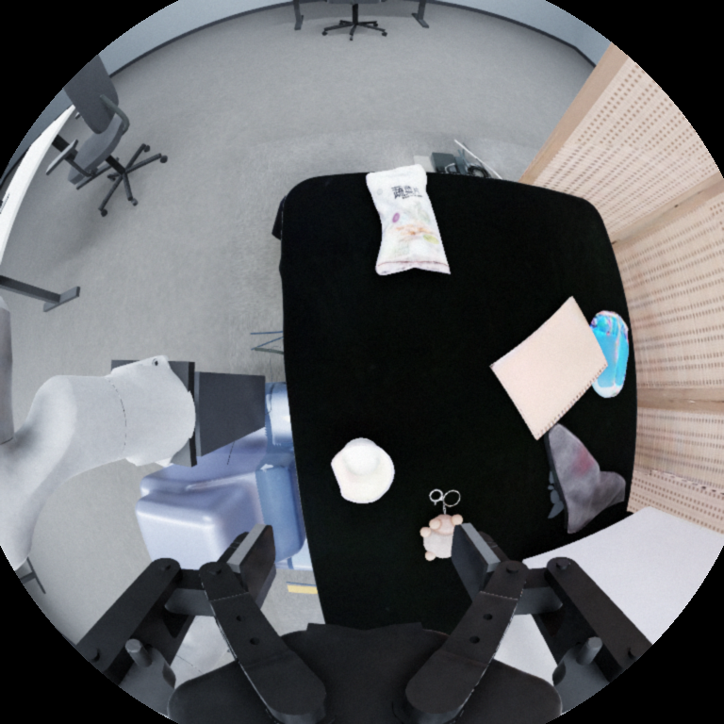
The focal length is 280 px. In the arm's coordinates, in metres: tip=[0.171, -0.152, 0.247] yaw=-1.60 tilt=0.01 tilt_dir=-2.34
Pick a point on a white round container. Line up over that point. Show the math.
White round container: at (371, 467)
Going straight down, the gripper lands at: (361, 442)
Offset right in the picture: about 0.014 m
Offset up in the picture: about -0.047 m
Picture right, in the arm's axes = (cos(yaw), sin(yaw)) = (cos(-1.60), sin(-1.60)) = (-0.029, -1.000)
Picture up, in the arm's axes = (-sin(yaw), cos(yaw)) = (1.000, -0.029)
Move = offset right * picture right + offset up * picture up = 0.014 * (-0.029, -1.000) + (-0.047) * (1.000, -0.029) = (-0.047, -0.013) m
Goal = tip + move = (0.171, -0.152) + (-0.047, -0.013) = (0.124, -0.165) m
Length of the move = sqrt((-0.047)^2 + (-0.013)^2) = 0.049 m
Already lined up (within 0.02 m)? 0.049 >= 0.02, so no
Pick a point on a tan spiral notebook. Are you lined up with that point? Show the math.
Tan spiral notebook: at (565, 376)
Going straight down, the gripper lands at: (361, 442)
Offset right in the picture: about 0.338 m
Offset up in the picture: about 0.077 m
Picture right, in the arm's axes = (cos(yaw), sin(yaw)) = (cos(-1.60), sin(-1.60)) = (-0.029, -1.000)
Picture up, in the arm's axes = (-sin(yaw), cos(yaw)) = (1.000, -0.029)
Move = offset right * picture right + offset up * picture up = 0.338 * (-0.029, -1.000) + 0.077 * (1.000, -0.029) = (0.067, -0.340) m
Goal = tip + move = (0.171, -0.152) + (0.067, -0.340) = (0.238, -0.492) m
Length of the move = sqrt(0.067^2 + (-0.340)^2) = 0.347 m
Lined up (within 0.02 m)? 0.347 >= 0.02, so no
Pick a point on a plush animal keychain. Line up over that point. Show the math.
Plush animal keychain: at (436, 534)
Going straight down, the gripper lands at: (361, 442)
Offset right in the picture: about 0.110 m
Offset up in the picture: about -0.153 m
Picture right, in the arm's axes = (cos(yaw), sin(yaw)) = (cos(-1.60), sin(-1.60)) = (-0.029, -1.000)
Picture up, in the arm's axes = (-sin(yaw), cos(yaw)) = (1.000, -0.029)
Move = offset right * picture right + offset up * picture up = 0.110 * (-0.029, -1.000) + (-0.153) * (1.000, -0.029) = (-0.156, -0.106) m
Goal = tip + move = (0.171, -0.152) + (-0.156, -0.106) = (0.015, -0.258) m
Length of the move = sqrt((-0.156)^2 + (-0.106)^2) = 0.189 m
Already lined up (within 0.02 m)? 0.189 >= 0.02, so no
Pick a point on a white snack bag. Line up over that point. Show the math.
White snack bag: at (403, 206)
Going straight down, the gripper lands at: (361, 442)
Offset right in the picture: about 0.066 m
Offset up in the picture: about 0.346 m
Picture right, in the arm's axes = (cos(yaw), sin(yaw)) = (cos(-1.60), sin(-1.60)) = (-0.029, -1.000)
Picture up, in the arm's axes = (-sin(yaw), cos(yaw)) = (1.000, -0.029)
Move = offset right * picture right + offset up * picture up = 0.066 * (-0.029, -1.000) + 0.346 * (1.000, -0.029) = (0.344, -0.076) m
Goal = tip + move = (0.171, -0.152) + (0.344, -0.076) = (0.515, -0.228) m
Length of the move = sqrt(0.344^2 + (-0.076)^2) = 0.352 m
Already lined up (within 0.02 m)? 0.352 >= 0.02, so no
